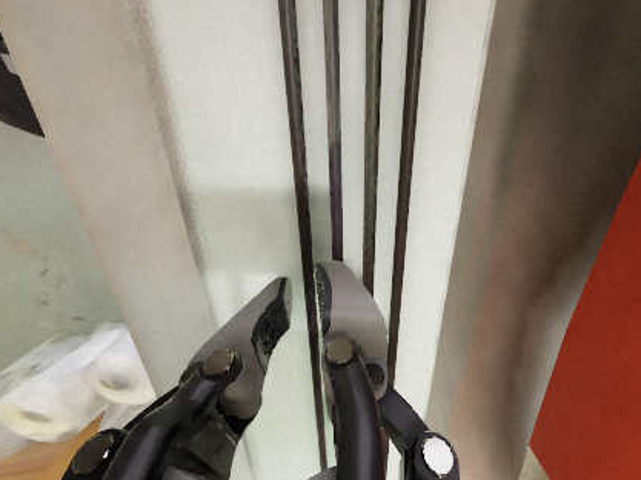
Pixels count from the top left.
From the lens, pixel (342, 6) is about 86 millimeters away.
In this image, pixel (342, 6) sits on the gripper's right.
